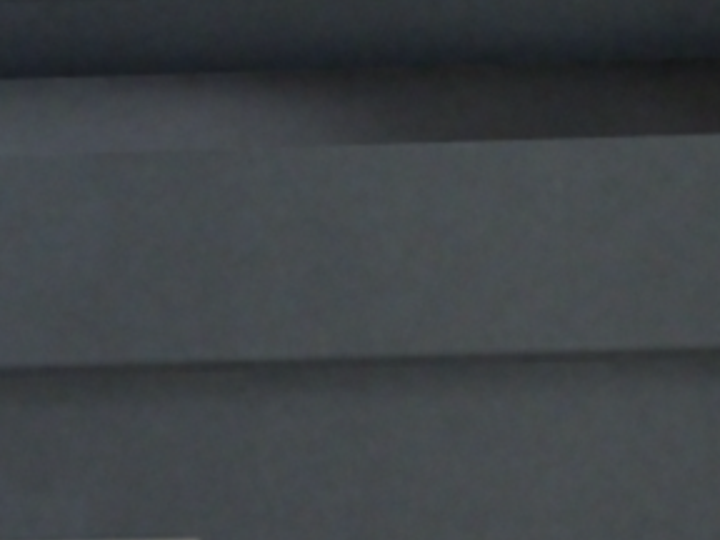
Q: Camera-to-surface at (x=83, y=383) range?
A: Roughly 0.488 metres.
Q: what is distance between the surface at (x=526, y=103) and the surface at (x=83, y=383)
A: Roughly 0.062 metres.
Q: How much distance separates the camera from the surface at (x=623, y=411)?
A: Roughly 0.487 metres.
